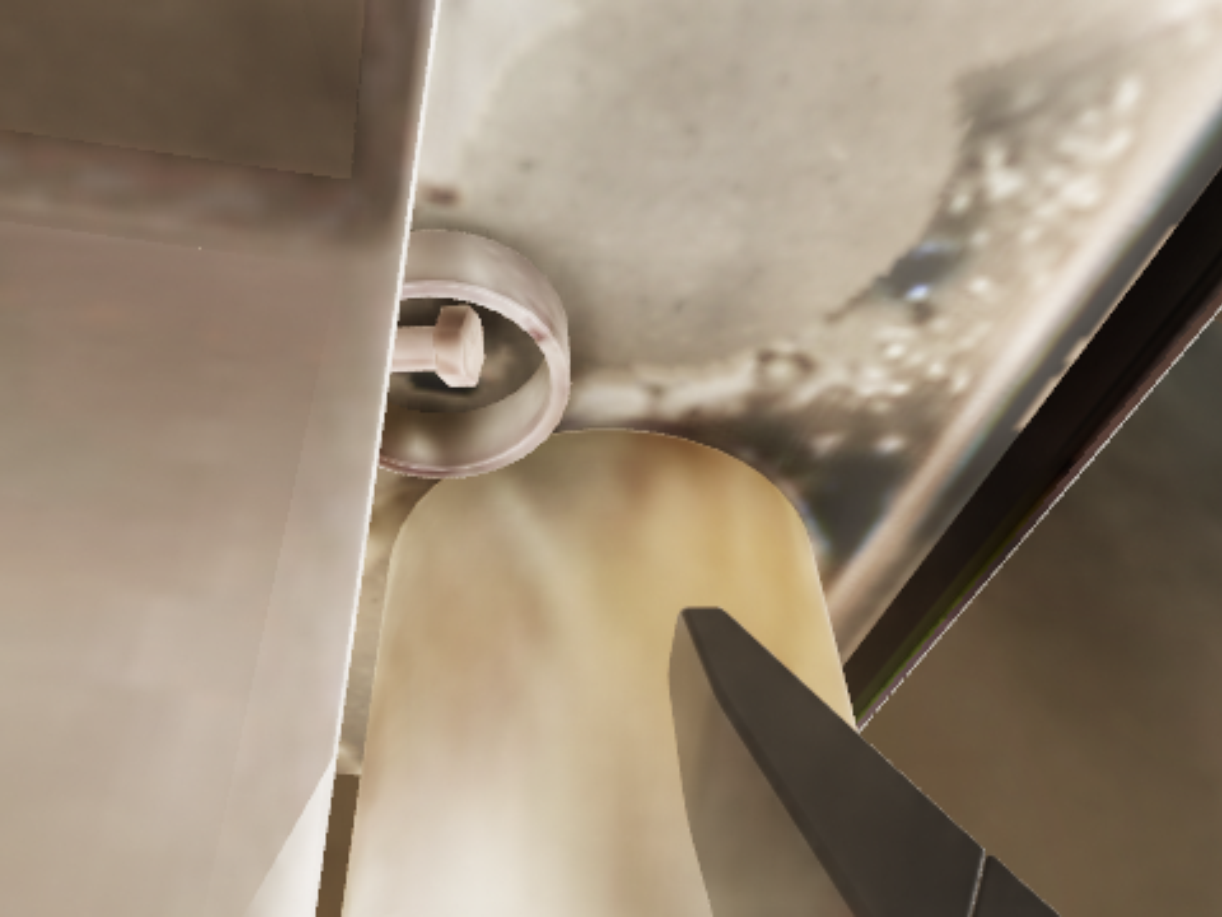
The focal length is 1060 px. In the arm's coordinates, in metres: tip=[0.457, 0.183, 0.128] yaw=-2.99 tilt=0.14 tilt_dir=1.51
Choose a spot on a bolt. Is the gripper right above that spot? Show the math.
Bolt: pixel (423, 345)
Where the gripper would land: (428, 279)
Offset right in the image: about -0.001 m
Offset up in the image: about -0.005 m
Image right, in the arm's axes = (cos(yaw), sin(yaw)) = (cos(-2.99), sin(-2.99)) = (-0.989, -0.151)
Image up, in the arm's axes = (-sin(yaw), cos(yaw)) = (0.151, -0.989)
Move = offset right * image right + offset up * image up = -0.001 * (-0.989, -0.151) + (-0.005) * (0.151, -0.989) = (0.000, 0.005) m
New position = tip + move = (0.457, 0.183) + (0.000, 0.005) = (0.457, 0.188) m
Length of the move = sqrt(0.000^2 + 0.005^2) = 0.005 m
Lined up (within 0.02 m)? 0.005 < 0.02, so yes
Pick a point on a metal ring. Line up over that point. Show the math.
Metal ring: pixel (462, 444)
Where the gripper would land: (428, 279)
Offset right in the image: about 0.005 m
Offset up in the image: about -0.023 m
Image right, in the arm's axes = (cos(yaw), sin(yaw)) = (cos(-2.99), sin(-2.99)) = (-0.989, -0.151)
Image up, in the arm's axes = (-sin(yaw), cos(yaw)) = (0.151, -0.989)
Move = offset right * image right + offset up * image up = 0.005 * (-0.989, -0.151) + (-0.023) * (0.151, -0.989) = (-0.008, 0.022) m
New position = tip + move = (0.457, 0.183) + (-0.008, 0.022) = (0.449, 0.205) m
Length of the move = sqrt((-0.008)^2 + 0.022^2) = 0.023 m
Lined up before moving (within 0.02 m)? 0.023 >= 0.02, so no
